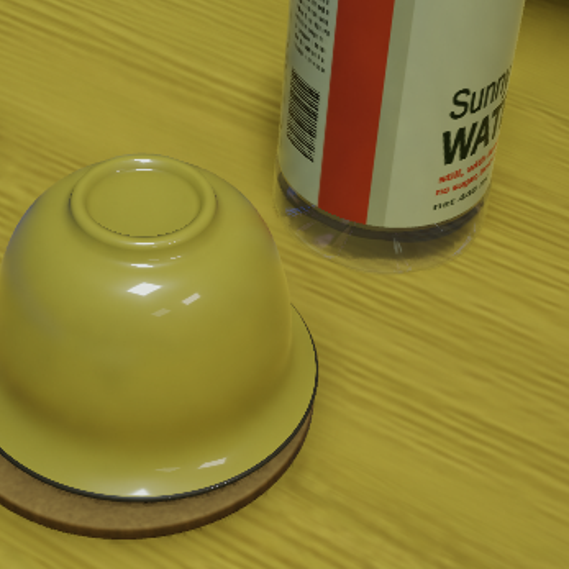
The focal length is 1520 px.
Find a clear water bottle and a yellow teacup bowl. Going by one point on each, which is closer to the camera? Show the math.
Clear water bottle: pixel (363, 110), depth: about 39.3 cm
Yellow teacup bowl: pixel (86, 382), depth: about 34.7 cm
Compare the depths: 34.7 < 39.3
Answer: yellow teacup bowl
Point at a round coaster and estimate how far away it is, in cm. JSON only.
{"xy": [20, 491], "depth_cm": 35.8}
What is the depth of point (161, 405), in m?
0.349
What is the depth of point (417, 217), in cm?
41.5
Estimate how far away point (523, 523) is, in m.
0.364
